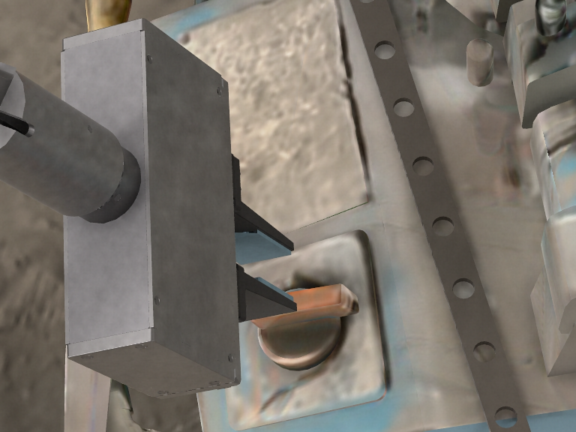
Operator: I need to know if the spot at (427, 101) is closer than 0.6 m to the camera. Write 1 for yes and 0 for no.
Robot: 0
Operator: Depth comparison between the spot at (547, 162) and the spot at (213, 28): which is farther?
Robot: spot at (213, 28)
Operator: Looking at this photo, what's the depth of the dark perforated flat bar at (417, 144) (m)? Just the number.
Robot: 1.189
Operator: In three-dimensional space, how far apart are the spot at (379, 309) and the dark perforated flat bar at (417, 144) (m)? Just the number.
Robot: 0.092
